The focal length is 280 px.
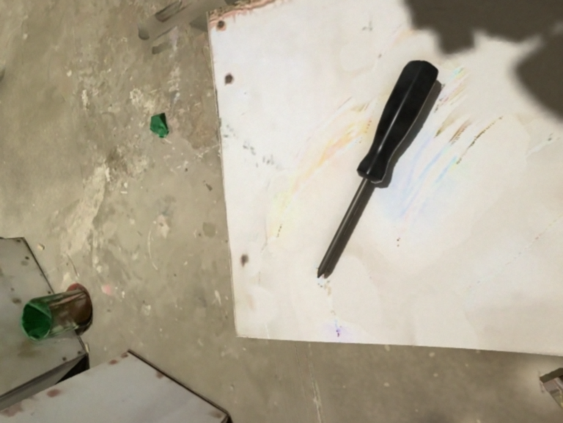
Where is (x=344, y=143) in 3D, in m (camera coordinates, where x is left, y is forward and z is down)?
(-0.052, 0.227, -0.055)

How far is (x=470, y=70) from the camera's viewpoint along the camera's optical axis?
0.649 ft

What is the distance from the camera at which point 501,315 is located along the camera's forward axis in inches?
7.64

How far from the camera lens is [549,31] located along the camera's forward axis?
0.601ft

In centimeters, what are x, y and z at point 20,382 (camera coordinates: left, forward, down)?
(58.4, 62.4, 38.2)

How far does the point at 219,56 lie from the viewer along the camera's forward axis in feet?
0.86

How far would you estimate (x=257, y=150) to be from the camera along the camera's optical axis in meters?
0.25

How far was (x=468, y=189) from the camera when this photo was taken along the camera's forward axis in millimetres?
199

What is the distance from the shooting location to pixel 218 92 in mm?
264

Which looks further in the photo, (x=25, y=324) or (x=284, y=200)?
(x=25, y=324)

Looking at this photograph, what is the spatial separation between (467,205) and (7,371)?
0.93m

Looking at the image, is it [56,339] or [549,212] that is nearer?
[549,212]

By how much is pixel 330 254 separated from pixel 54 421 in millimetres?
597

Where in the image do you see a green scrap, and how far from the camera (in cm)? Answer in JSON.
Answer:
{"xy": [155, 125], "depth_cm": 65.9}

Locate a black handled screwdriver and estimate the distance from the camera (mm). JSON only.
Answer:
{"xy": [425, 76], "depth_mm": 187}

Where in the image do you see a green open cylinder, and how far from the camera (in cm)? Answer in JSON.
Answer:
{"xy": [42, 311], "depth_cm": 73.1}

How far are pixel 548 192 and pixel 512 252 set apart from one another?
0.04 metres

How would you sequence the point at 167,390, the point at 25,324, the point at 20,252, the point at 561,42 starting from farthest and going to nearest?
1. the point at 20,252
2. the point at 25,324
3. the point at 167,390
4. the point at 561,42

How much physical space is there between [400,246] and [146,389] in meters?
0.66

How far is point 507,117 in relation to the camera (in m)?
0.19
